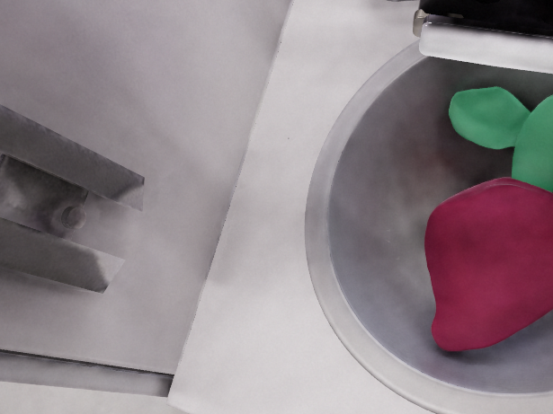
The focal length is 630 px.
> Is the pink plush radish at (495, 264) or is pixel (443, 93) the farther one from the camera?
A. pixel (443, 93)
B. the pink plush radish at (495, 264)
A. pixel (443, 93)
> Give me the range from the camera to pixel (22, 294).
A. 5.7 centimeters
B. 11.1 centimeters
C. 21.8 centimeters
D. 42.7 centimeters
C. 21.8 centimeters
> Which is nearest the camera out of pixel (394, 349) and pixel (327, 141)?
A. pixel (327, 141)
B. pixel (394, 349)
B. pixel (394, 349)
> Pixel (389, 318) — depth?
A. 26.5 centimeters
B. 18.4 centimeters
A. 26.5 centimeters
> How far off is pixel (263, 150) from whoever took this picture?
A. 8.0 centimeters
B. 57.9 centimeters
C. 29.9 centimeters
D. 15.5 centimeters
C. 29.9 centimeters
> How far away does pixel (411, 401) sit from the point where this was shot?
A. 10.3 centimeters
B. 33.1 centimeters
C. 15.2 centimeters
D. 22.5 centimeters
D. 22.5 centimeters
